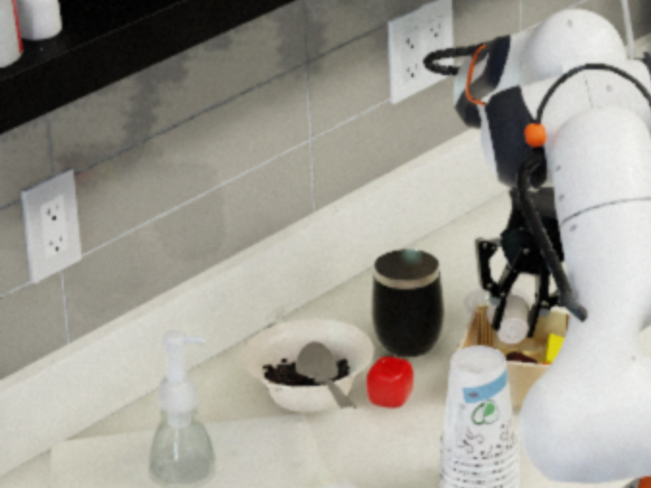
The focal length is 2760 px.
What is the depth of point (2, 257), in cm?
298.8
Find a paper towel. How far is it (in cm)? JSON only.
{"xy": [246, 458], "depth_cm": 309.7}
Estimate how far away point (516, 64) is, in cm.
288.3
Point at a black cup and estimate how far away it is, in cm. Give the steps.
Location: (410, 288)
Opposite edges: (407, 248), (407, 358)
Size in pixels = 358 - 248 = 110 px
Actual size ~ 13.2 cm
Depth = focal length * actual size / size in pixels = 2760 * 13.2 / 110 = 331.2 cm
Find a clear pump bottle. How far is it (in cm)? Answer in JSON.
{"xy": [180, 442], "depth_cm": 301.2}
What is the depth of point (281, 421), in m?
3.16
